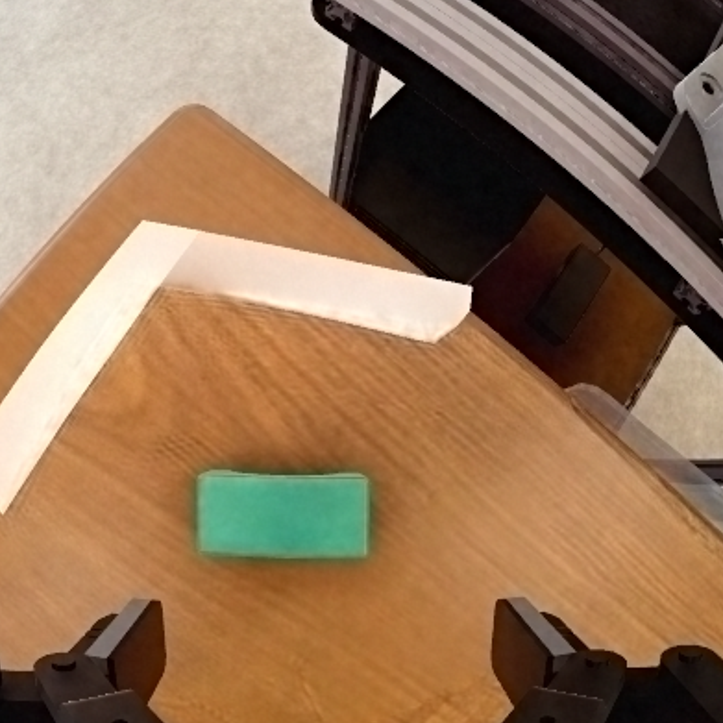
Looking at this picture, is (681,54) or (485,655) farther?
(681,54)

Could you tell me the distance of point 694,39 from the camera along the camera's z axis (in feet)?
1.051

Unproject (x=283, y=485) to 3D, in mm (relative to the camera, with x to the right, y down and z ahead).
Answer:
(-26, 43, 194)

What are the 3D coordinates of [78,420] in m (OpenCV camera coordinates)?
(-0.116, 0.026, 0.217)

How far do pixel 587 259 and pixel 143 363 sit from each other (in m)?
0.678

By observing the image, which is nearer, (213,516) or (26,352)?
(213,516)

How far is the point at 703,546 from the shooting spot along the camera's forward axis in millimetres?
239

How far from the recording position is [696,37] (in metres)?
0.321

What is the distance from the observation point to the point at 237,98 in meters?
0.950

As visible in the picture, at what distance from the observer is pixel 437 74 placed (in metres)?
0.290

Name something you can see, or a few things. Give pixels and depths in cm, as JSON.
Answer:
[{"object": "green arch block", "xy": [337, 524], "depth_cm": 19.5}]

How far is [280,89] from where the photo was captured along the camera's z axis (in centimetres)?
96.2

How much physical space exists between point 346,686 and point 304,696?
0.059ft

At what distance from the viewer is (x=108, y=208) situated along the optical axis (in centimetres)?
23.0

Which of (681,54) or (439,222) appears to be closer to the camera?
(681,54)

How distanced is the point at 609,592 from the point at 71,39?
1.242 m

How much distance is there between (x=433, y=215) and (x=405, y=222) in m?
0.057

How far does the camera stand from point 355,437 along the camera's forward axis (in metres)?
0.229
